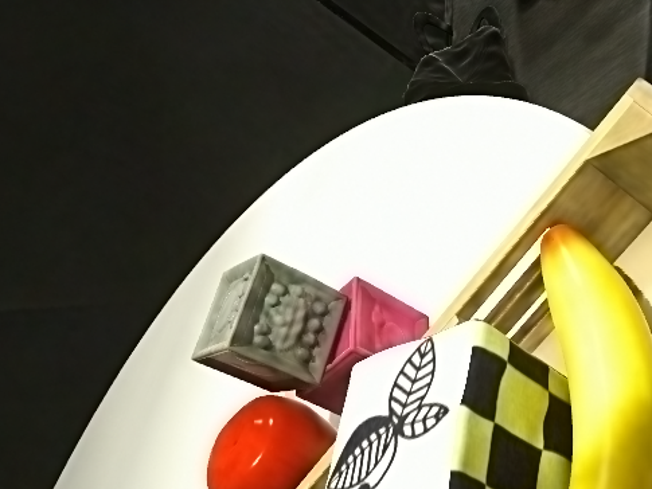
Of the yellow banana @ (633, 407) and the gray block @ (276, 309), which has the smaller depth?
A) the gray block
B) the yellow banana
B) the yellow banana

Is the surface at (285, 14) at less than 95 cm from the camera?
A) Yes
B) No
B) No

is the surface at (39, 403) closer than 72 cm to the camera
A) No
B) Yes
A) No

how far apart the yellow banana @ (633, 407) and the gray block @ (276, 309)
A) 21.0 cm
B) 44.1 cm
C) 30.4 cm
A) 21.0 cm

